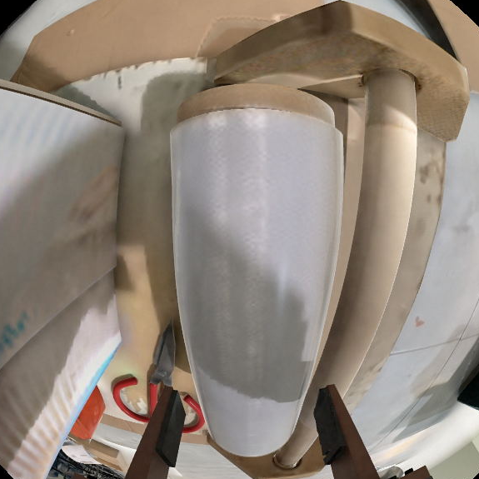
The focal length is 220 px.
The sideways and vertical offset from the gripper's axis to pixel column 183, row 88 is 4.2 centimetres to the left and 17.2 centimetres up.
Aiming the tool tip at pixel column 293, row 59 without moving forward requires 2.0 centimetres to the right and 17.0 centimetres up.
Right now, the red handled scissors at column 164, row 363 are 10.8 centimetres from the gripper tips.
Pixel column 110, row 311 is located 12.7 centimetres from the end effector's fingertips.
The forward distance from the fingertips along the gripper's pointing direction to pixel column 183, row 88 is 7.4 centimetres.
